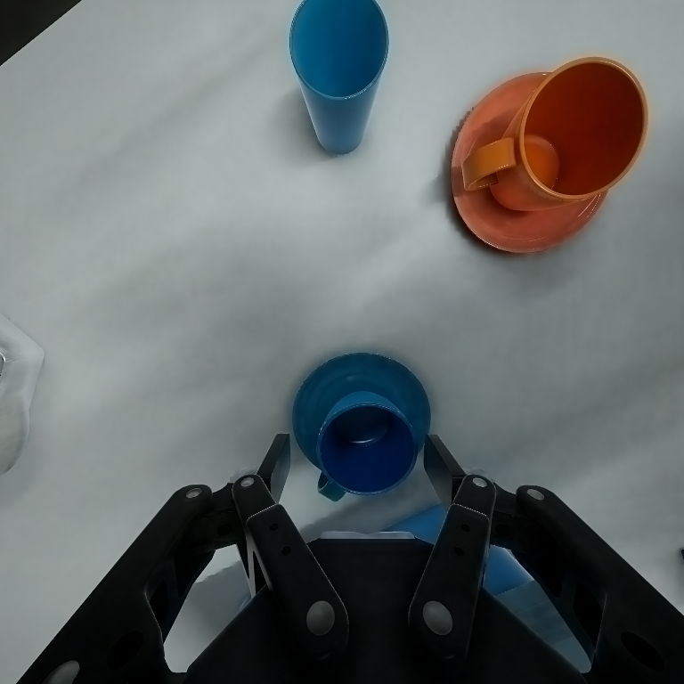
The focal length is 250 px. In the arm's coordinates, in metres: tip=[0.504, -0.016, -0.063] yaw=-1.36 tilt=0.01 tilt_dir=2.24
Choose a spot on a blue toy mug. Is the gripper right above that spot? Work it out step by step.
Blue toy mug: at (371, 450)
Where the gripper would land: (353, 417)
Gap right in the picture: about 0.013 m
Gap up in the picture: about -0.022 m
Picture right, in the arm's axes = (cos(yaw), sin(yaw)) = (cos(-1.36), sin(-1.36)) = (0.209, -0.978)
Picture up, in the arm's axes = (-sin(yaw), cos(yaw)) = (0.978, 0.209)
Move = gap right * picture right + gap up * picture up = 0.013 * (0.209, -0.978) + (-0.022) * (0.978, 0.209) = (-0.019, -0.017) m
Goal = tip + move = (0.504, -0.016) + (-0.019, -0.017) = (0.485, -0.033) m
Length of the move = sqrt((-0.019)^2 + (-0.017)^2) = 0.025 m
Lined up (within 0.02 m)? 0.025 >= 0.02, so no
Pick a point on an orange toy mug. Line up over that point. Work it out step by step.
Orange toy mug: at (570, 149)
Where the gripper would land: (353, 417)
Gap right in the picture: about 0.122 m
Gap up in the picture: about 0.170 m
Picture right, in the arm's axes = (cos(yaw), sin(yaw)) = (cos(-1.36), sin(-1.36)) = (0.209, -0.978)
Picture up, in the arm's axes = (-sin(yaw), cos(yaw)) = (0.978, 0.209)
Move = gap right * picture right + gap up * picture up = 0.122 * (0.209, -0.978) + 0.170 * (0.978, 0.209) = (0.192, -0.084) m
Goal = tip + move = (0.504, -0.016) + (0.192, -0.084) = (0.696, -0.100) m
Length of the move = sqrt(0.192^2 + (-0.084)^2) = 0.210 m
Lined up to begin with (within 0.02 m)? 0.210 >= 0.02, so no
